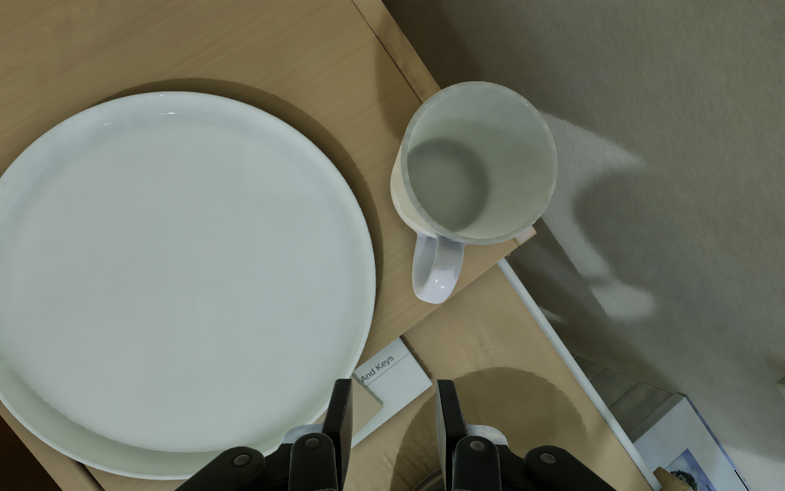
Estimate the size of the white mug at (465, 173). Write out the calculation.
Real span ≈ 10.4 cm
Edges: (407, 224), (538, 111)
Span in the image = √((538 − 407)² + (224 − 111)²) = 173 px
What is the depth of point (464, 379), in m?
0.357
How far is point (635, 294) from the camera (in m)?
0.449
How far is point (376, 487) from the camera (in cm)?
34.5
